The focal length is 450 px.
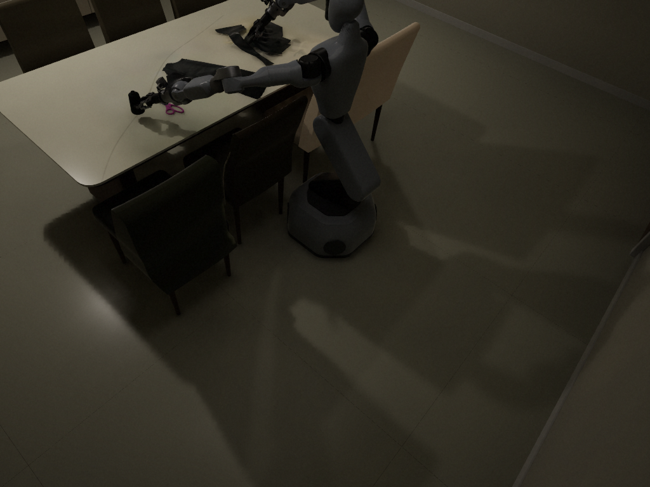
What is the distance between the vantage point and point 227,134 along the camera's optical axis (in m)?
2.82

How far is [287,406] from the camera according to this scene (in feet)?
7.43

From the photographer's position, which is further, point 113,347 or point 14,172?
point 14,172

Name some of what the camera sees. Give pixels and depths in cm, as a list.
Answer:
- chair (153, 227): 180.8 cm
- dark fabric strip (236, 29): 303.1 cm

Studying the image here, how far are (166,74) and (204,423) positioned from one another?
195.5cm

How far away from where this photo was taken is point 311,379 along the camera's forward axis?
2.36 metres

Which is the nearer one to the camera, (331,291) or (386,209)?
(331,291)

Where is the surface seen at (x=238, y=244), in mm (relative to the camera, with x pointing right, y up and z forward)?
(-548, -6, 2886)

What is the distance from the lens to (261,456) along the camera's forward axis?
6.918 ft

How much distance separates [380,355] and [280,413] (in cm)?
62.2

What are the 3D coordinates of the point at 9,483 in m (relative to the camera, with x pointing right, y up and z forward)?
(-1.366, -1.041, 1.961)

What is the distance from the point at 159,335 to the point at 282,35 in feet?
6.87

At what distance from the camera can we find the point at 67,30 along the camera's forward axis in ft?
9.43

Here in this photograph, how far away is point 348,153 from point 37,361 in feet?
6.33

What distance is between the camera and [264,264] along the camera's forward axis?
2801 mm

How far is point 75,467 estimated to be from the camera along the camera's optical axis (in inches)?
79.50

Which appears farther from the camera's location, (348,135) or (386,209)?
(386,209)

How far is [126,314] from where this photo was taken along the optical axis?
2511 mm
